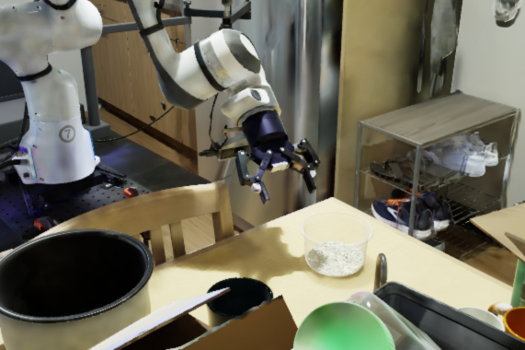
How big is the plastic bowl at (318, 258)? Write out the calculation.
Real size ≈ 11.8 cm
Edge pixels: (304, 243), (367, 243)
Size in the image = 367 - 304 = 63 px
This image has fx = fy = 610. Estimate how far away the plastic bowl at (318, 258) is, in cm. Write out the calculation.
Depth = focal length × real size / size in the image = 610 × 11.8 / 63 = 114.3 cm
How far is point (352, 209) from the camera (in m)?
1.384
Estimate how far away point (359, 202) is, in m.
2.550
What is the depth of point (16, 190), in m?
1.430
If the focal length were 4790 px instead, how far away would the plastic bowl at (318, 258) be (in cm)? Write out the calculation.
Depth = focal length × real size / size in the image = 4790 × 11.8 / 63 = 897.2 cm
